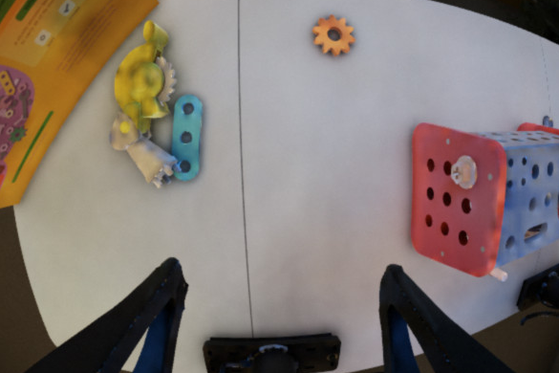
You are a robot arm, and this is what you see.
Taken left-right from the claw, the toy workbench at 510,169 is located 0.211 meters right.
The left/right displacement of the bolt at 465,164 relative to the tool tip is 0.176 meters right.
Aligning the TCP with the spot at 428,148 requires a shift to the right.
